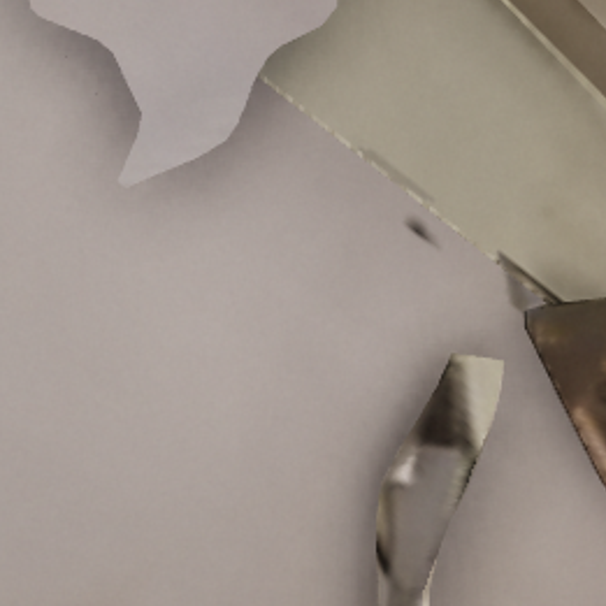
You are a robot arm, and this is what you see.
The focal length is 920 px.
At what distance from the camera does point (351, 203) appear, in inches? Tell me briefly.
Point (351, 203) appears at a camera distance of 4.1 in.
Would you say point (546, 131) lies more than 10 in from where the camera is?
no
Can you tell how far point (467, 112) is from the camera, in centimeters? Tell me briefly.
The camera is separated from point (467, 112) by 10.5 cm.
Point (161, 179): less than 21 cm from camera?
yes
